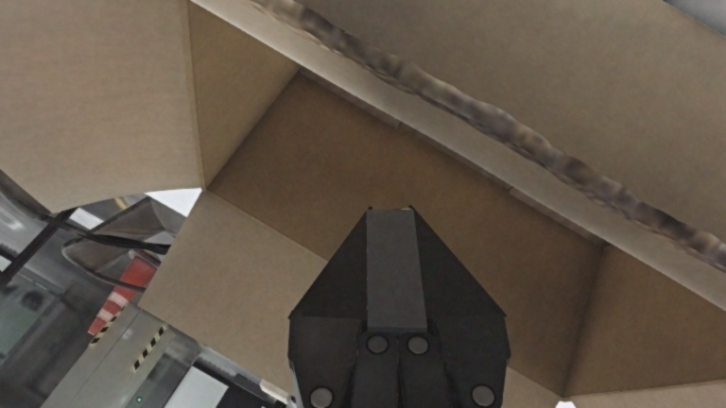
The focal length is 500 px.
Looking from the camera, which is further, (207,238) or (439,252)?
(207,238)

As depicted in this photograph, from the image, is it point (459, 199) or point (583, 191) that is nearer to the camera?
point (583, 191)

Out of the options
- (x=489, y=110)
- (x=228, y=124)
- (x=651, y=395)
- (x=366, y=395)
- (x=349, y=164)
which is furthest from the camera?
(x=349, y=164)

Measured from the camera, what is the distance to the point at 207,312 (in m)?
0.263

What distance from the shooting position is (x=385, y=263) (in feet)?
0.373

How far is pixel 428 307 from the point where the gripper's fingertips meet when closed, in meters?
0.033

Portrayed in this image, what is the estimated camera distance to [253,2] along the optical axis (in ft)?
0.232

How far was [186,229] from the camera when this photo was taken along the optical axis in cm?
26.1

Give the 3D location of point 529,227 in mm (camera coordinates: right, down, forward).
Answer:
(100, 14, 299)

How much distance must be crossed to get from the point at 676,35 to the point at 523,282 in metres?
0.150

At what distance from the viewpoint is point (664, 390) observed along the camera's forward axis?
20.1 centimetres

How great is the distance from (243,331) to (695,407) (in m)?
0.204

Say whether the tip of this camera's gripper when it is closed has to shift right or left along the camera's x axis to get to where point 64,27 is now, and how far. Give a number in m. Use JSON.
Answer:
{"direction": "left", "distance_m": 0.093}

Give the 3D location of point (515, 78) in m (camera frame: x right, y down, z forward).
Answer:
(0.046, -0.037, 0.150)

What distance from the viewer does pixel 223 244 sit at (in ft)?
0.859

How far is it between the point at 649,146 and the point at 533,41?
4.8cm

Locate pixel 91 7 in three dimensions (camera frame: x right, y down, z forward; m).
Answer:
(-0.076, -0.055, 0.141)

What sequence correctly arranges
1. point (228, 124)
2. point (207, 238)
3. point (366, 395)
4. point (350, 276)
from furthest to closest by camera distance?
point (207, 238), point (228, 124), point (350, 276), point (366, 395)

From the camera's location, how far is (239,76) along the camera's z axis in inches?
8.74

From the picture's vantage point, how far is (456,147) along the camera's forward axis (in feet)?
0.306

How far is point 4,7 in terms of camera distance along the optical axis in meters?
0.130

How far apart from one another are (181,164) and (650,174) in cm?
19.0

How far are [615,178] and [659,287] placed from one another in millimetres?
124

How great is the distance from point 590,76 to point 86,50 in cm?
15.7

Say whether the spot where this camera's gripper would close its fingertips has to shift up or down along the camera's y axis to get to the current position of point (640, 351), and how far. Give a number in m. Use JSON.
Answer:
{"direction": "down", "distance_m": 0.054}

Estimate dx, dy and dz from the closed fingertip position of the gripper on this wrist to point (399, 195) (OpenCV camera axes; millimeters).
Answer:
(14, -17, 151)

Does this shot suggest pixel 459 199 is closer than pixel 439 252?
No
